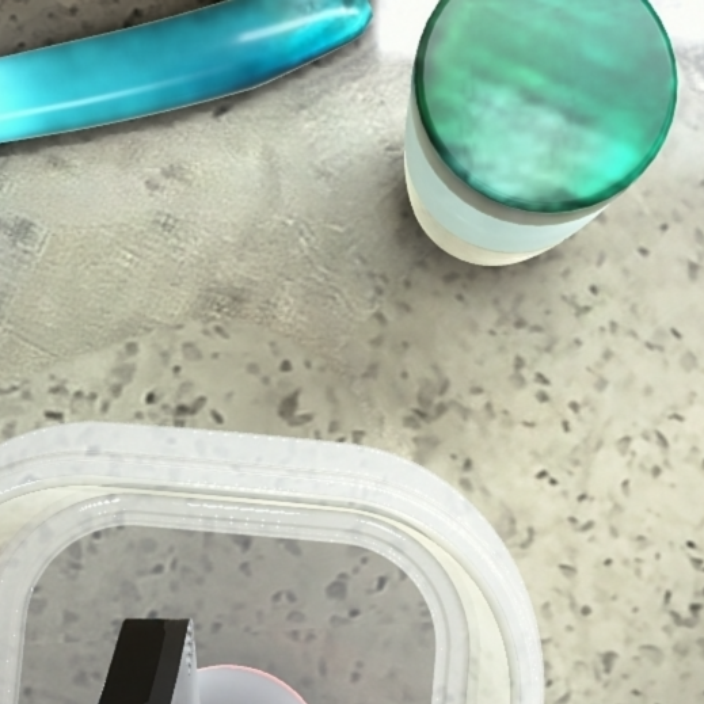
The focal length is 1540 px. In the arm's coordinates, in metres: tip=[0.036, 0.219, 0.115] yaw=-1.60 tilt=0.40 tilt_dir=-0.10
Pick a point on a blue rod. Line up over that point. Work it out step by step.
Blue rod: pixel (8, 91)
Spot straight below the gripper: (437, 549)
Offset right in the picture ~ -0.093 m
Offset up in the picture ~ 0.096 m
Picture right, in the arm's axes = (cos(yaw), sin(yaw)) = (cos(-1.60), sin(-1.60)) = (-0.029, -1.000)
Picture up, in the arm's axes = (-sin(yaw), cos(yaw)) = (1.000, -0.029)
Move = offset right * picture right + offset up * picture up = -0.093 * (-0.029, -1.000) + 0.096 * (1.000, -0.029) = (0.099, 0.090) m
Goal = tip + move = (0.036, 0.219) + (0.099, 0.090) = (0.135, 0.309) m
Length of the move = sqrt(0.099**2 + 0.090**2) = 0.134 m
Lined up to begin with (within 0.02 m)? 0.134 >= 0.02, so no
